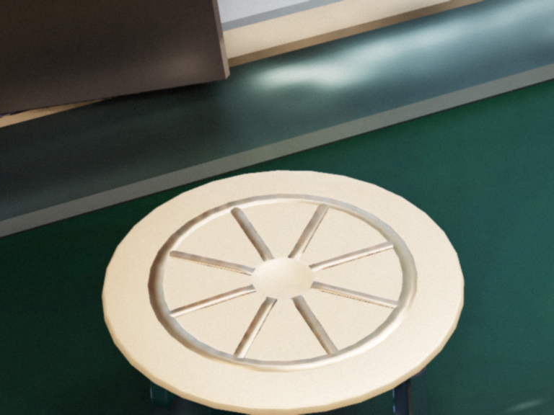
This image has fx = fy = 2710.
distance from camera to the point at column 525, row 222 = 91.9 cm
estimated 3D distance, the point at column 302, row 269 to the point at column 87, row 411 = 9.2 cm
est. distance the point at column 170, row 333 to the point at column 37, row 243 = 13.9 cm
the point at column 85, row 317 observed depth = 89.0 cm
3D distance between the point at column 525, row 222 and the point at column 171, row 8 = 14.4 cm
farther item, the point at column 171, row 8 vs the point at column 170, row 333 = the point at column 171, row 8
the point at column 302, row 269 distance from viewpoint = 81.3 cm
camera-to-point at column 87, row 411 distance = 85.6 cm
